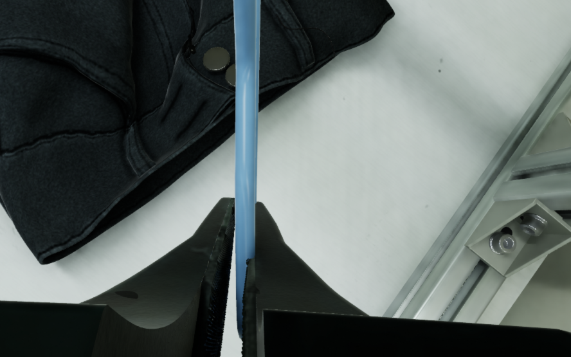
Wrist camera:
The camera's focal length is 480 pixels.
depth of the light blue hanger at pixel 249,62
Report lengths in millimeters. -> 92 mm.
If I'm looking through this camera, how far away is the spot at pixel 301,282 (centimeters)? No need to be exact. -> 9 cm.
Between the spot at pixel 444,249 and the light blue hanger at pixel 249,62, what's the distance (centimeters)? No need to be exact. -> 31 cm.
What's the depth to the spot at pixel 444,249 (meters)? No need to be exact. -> 0.36 m.
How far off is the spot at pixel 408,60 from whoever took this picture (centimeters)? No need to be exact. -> 39 cm.
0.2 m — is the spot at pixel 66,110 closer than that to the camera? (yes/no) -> No.
